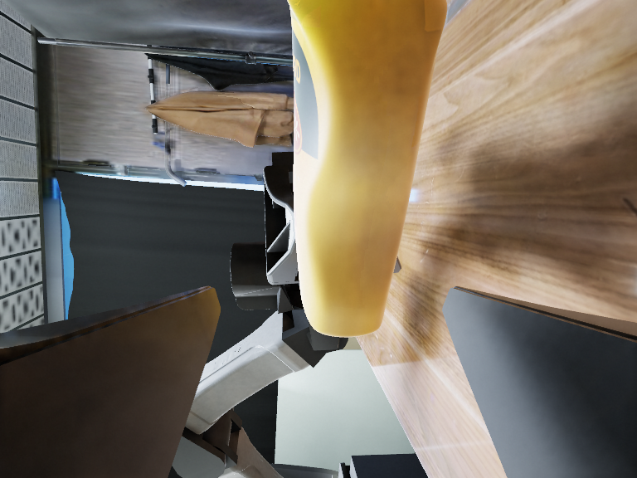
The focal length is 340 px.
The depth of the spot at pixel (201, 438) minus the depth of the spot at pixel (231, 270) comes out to 3.6 inches.
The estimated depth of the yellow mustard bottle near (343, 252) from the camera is 6.0 inches.
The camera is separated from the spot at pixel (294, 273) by 9.5 inches.
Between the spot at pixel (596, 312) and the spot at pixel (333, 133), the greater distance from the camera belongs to the spot at pixel (596, 312).
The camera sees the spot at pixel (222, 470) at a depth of 17.6 inches.
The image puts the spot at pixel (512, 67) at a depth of 9.6 inches.
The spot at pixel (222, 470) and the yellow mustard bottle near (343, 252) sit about 17.4 inches from each other.
